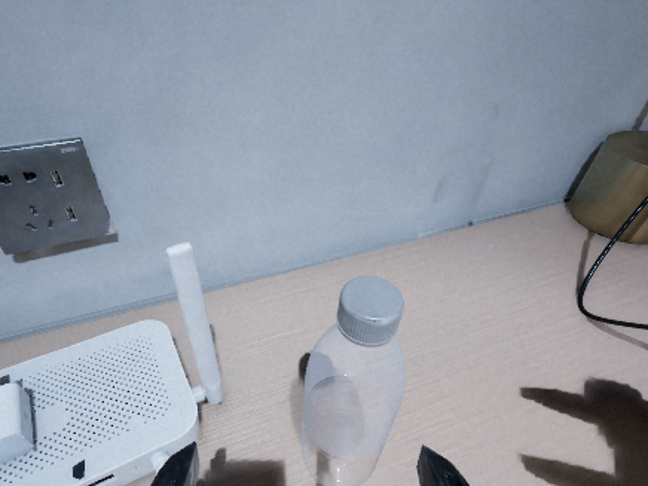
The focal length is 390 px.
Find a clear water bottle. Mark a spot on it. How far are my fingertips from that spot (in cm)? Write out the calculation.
Where the fingertips would meet: pixel (308, 460), depth ≈ 11.2 cm
Clear water bottle: pixel (344, 410), depth ≈ 20.1 cm
Ahead = object depth - fingertip depth = 20.1 - 11.2 = 8.9 cm
Right of the fingertips ≈ 2.3 cm
Down from the fingertips ≈ 1.9 cm
Distance = √(ahead² + right² + down²) = √(8.9² + 2.3² + 1.9²) = 9.4 cm
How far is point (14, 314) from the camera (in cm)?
36.9
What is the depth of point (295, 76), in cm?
31.7
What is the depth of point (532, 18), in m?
0.359
